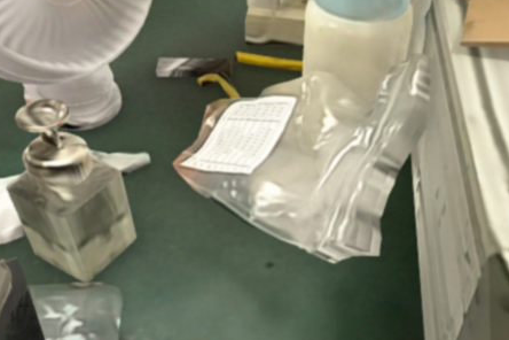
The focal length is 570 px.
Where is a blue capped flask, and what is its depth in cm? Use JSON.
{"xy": [370, 61], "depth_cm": 40.9}
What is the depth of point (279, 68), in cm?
55.9
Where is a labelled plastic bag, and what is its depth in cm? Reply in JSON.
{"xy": [247, 154], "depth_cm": 40.1}
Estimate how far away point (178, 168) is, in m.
0.406
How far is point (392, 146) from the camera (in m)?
0.355
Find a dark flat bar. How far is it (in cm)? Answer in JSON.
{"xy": [221, 68], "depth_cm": 54.3}
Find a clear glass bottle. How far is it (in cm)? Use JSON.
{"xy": [98, 228], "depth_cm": 35.2}
